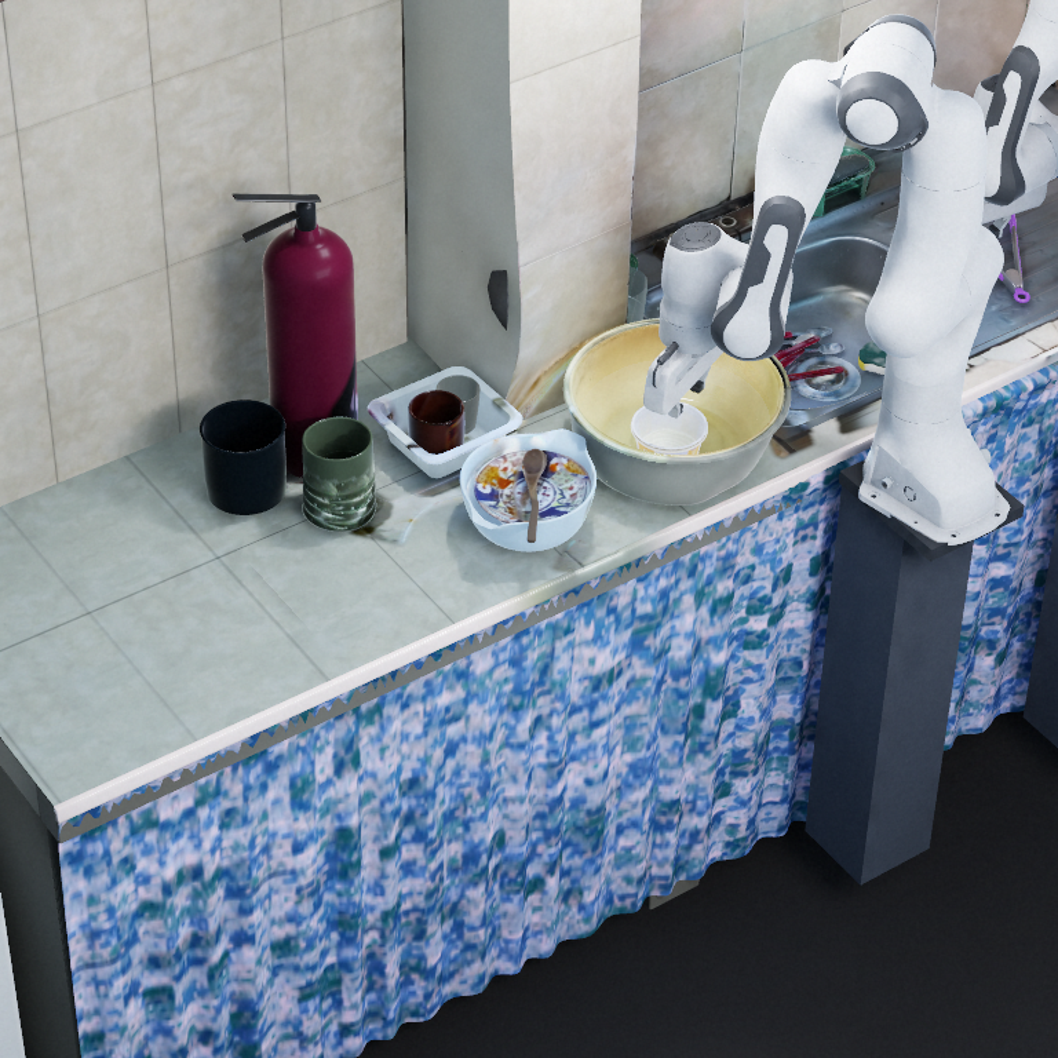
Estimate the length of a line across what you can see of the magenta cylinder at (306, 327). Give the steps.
True size: about 12.6 cm
Edge pixels: (266, 335), (355, 319)
Apparent size = sqrt((355 - 266)^2 + (335 - 319)^2) = 90 px
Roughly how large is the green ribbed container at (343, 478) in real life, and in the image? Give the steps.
True size: about 15.9 cm
Edge pixels: (338, 417), (338, 531)
Apparent size = 531 - 417 = 114 px
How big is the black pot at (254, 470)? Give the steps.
True size: about 16.3 cm
Edge pixels: (241, 399), (245, 514)
Apparent size = sqrt((245 - 241)^2 + (514 - 399)^2) = 115 px
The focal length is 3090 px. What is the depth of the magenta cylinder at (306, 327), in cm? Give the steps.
Depth = focal length * true size / apparent size = 3090 * 12.6 / 90 = 432.6 cm
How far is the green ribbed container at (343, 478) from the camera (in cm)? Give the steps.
Depth = focal length * true size / apparent size = 3090 * 15.9 / 114 = 431.0 cm
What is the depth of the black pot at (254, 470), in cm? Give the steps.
Depth = focal length * true size / apparent size = 3090 * 16.3 / 115 = 438.0 cm
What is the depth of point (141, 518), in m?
4.334
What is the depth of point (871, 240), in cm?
488.6
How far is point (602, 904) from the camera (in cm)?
483.3
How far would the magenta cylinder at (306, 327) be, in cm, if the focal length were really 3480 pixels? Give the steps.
Depth = focal length * true size / apparent size = 3480 * 12.6 / 90 = 487.2 cm
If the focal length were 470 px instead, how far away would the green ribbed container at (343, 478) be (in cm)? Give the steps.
Depth = focal length * true size / apparent size = 470 * 15.9 / 114 = 65.6 cm
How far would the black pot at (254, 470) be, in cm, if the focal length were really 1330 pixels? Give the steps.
Depth = focal length * true size / apparent size = 1330 * 16.3 / 115 = 188.5 cm
